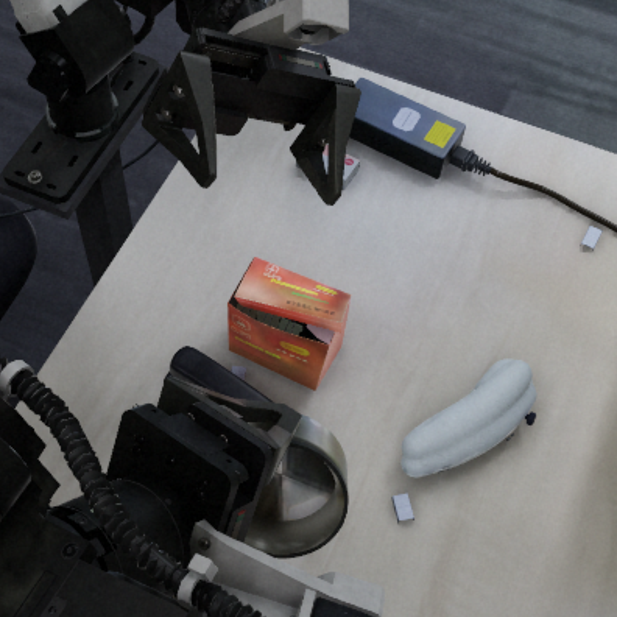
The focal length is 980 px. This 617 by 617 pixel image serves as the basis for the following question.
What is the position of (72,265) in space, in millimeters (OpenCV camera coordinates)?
(-429, -78, 1771)

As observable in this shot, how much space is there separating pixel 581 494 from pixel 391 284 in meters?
0.250

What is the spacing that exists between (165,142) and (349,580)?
32.1 centimetres

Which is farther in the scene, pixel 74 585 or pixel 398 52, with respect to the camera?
pixel 398 52

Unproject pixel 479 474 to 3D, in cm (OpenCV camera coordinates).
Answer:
(14.1, 13.7, 81.5)

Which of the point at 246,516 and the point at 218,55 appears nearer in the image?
the point at 246,516

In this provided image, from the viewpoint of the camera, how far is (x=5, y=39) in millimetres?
2064

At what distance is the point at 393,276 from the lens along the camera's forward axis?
3.001 ft

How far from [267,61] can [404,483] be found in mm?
365

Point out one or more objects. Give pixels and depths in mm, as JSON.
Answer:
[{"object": "black power adapter", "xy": [398, 134], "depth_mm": 961}, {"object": "red cardboard box", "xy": [287, 299], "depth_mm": 796}]

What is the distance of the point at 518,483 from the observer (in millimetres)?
812

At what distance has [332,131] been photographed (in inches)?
25.72

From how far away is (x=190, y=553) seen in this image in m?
0.424

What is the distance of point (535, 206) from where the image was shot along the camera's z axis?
967mm

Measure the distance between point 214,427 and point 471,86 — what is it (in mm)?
1742

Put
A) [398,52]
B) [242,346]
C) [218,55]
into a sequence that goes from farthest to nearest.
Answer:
[398,52]
[242,346]
[218,55]

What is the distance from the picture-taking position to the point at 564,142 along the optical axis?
1.013m

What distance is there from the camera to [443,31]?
2.140 m
